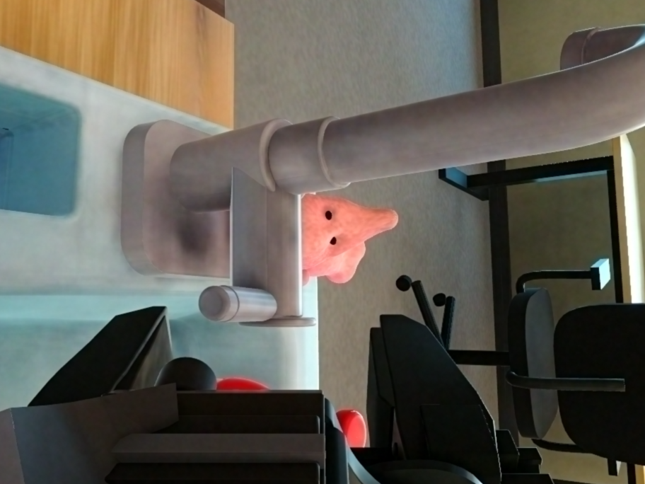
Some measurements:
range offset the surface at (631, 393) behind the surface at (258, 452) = 1622 mm
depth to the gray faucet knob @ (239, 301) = 151 mm
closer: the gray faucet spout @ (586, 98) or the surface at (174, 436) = the surface at (174, 436)
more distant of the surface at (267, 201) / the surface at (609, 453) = the surface at (609, 453)
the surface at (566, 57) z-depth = 193 mm
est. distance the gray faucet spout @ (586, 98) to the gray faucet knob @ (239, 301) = 95 mm
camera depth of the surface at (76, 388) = 106 mm
